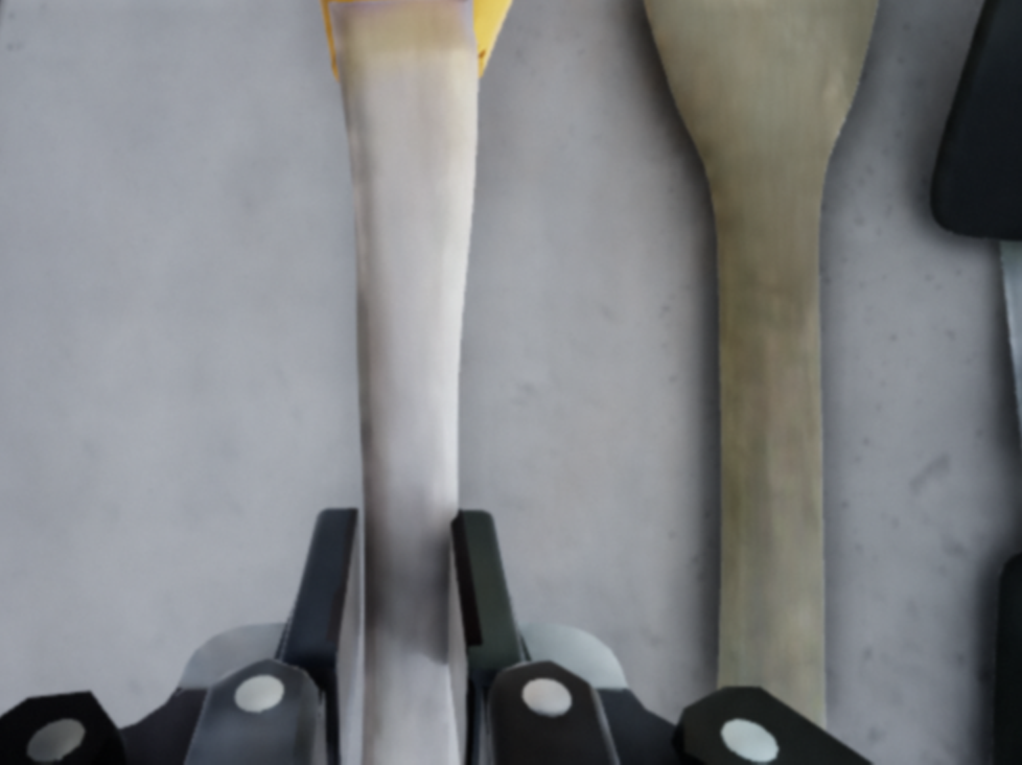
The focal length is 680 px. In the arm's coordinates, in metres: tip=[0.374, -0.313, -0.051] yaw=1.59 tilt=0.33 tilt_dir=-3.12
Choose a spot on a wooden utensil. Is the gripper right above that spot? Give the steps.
Wooden utensil: at (777, 75)
Going straight down, the gripper lands at: (407, 512)
Offset right in the image ~ 0.079 m
Offset up in the image ~ 0.095 m
Image right, in the arm's axes = (cos(yaw), sin(yaw)) = (cos(1.59), sin(1.59)) = (-0.019, 1.000)
Image up, in the arm's axes = (-sin(yaw), cos(yaw)) = (-1.000, -0.019)
Move = offset right * image right + offset up * image up = 0.079 * (-0.019, 1.000) + 0.095 * (-1.000, -0.019) = (-0.097, 0.077) m
Goal = tip + move = (0.374, -0.313) + (-0.097, 0.077) = (0.277, -0.236) m
Distance to move = sqrt((-0.097)**2 + 0.077**2) = 0.124 m
Lined up (within 0.02 m)? 0.124 >= 0.02, so no
